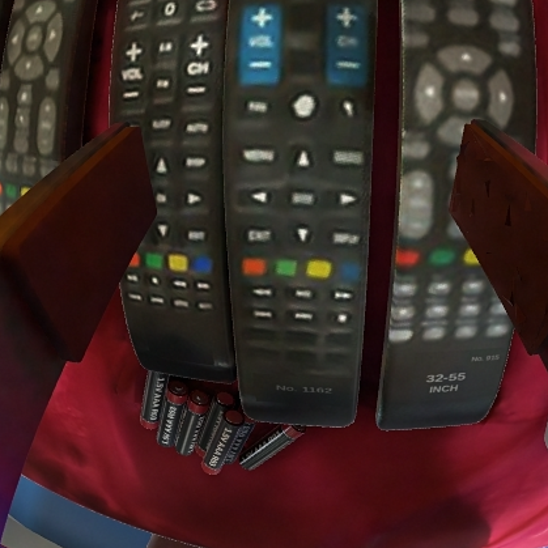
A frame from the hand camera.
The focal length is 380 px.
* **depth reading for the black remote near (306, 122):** 4 inches
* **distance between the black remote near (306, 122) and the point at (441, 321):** 3 inches
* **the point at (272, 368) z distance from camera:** 5 inches
